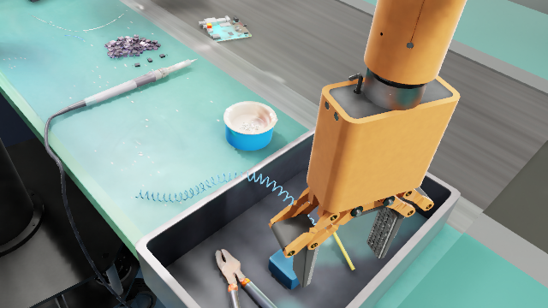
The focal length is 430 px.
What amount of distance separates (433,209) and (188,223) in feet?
1.132

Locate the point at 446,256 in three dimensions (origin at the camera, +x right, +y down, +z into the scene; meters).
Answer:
(0.238, 0.141, 0.587)

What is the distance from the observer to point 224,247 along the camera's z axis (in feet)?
1.870

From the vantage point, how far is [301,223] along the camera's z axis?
32.8 cm

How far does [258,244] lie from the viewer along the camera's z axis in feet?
1.894

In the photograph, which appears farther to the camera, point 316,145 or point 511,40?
point 511,40

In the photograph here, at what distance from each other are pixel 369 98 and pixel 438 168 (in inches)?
20.55

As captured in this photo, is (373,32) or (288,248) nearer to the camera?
(373,32)

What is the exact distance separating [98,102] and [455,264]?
65.1cm

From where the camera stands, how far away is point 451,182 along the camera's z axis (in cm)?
70.2

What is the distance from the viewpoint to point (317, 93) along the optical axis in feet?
2.837

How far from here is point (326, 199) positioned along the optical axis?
289 mm

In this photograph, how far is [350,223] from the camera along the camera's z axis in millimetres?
613

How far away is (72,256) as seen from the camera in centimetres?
84.5

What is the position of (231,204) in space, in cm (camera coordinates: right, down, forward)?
(-5.8, 6.8, 57.9)

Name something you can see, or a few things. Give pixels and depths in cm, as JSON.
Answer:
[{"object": "cutting pliers", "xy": [230, 270], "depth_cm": 53.4}, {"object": "soldering iron cable", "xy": [46, 143], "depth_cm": 69.2}, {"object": "circuit board", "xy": [232, 27], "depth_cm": 104.2}, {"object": "blue container", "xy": [255, 116], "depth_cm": 74.8}]

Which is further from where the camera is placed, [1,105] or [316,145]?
[1,105]

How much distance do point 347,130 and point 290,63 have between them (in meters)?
0.723
